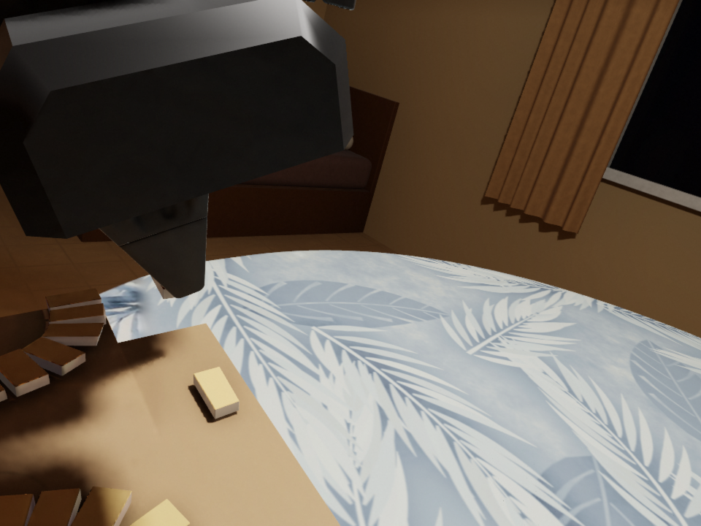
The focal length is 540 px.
how far behind the spot at (247, 39), depth-wise, is the spot at (96, 310), in centimetres? Number only. 12.9
i need the depth for the spot at (196, 177)
Use centimetres. Number only. 9.0
Checking: how far is the spot at (94, 175) from the spot at (128, 53), in centimetres? Number only. 1.9
The spot at (202, 264) farther than the spot at (94, 175) by, in centimetres? Number only. 10.5
What's the length of the vector from the spot at (196, 177) to the spot at (19, 141), in centimetres? Number only. 2.6
Camera-to-spot at (128, 53) range, in centimetres? Number only. 7.8
What distance is the spot at (19, 141) from the camera at, in centimetres? Number only. 7.5
Distance of the spot at (202, 264) relative to the spot at (96, 310), in centimetres? Number only. 6.1
